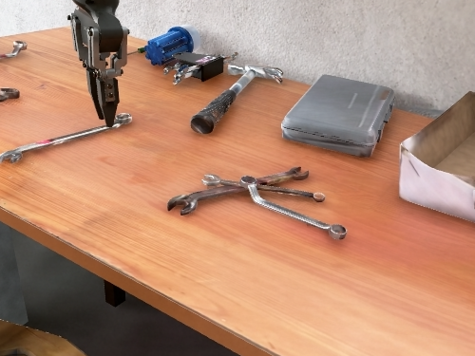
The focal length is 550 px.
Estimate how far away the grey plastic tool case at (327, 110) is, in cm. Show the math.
Physical size ~ 13.1 cm
Opposite edges: (295, 103), (384, 124)
Size in pixels = sqrt((384 - 295)**2 + (124 - 103)**2) = 91 px
Distance = focal length * physical size / size in pixels = 550 * 13.1 / 91 = 79.2 cm
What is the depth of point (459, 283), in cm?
50.8
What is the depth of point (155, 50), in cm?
100.4
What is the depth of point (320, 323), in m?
0.445
